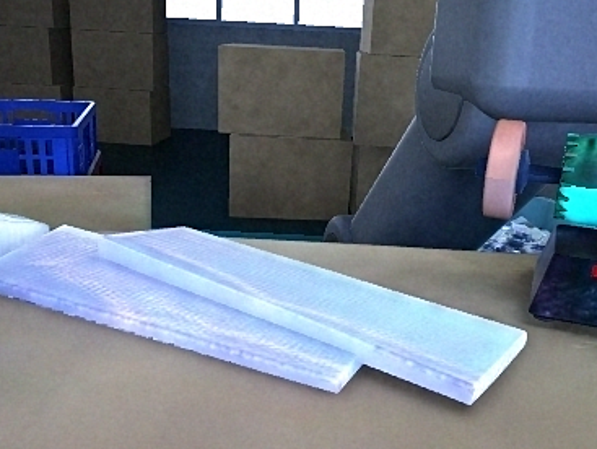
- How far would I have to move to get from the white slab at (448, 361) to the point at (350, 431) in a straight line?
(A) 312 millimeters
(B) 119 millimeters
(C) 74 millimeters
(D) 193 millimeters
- C
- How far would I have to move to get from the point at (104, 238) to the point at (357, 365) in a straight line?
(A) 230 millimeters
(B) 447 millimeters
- A
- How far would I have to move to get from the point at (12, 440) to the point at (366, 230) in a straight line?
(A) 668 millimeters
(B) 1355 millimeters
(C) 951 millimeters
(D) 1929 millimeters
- A
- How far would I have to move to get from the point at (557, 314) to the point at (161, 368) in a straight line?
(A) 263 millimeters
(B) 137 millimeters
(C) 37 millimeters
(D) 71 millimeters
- A
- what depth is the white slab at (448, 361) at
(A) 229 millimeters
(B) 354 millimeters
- B
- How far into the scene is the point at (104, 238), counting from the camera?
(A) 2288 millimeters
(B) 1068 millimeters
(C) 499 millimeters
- C
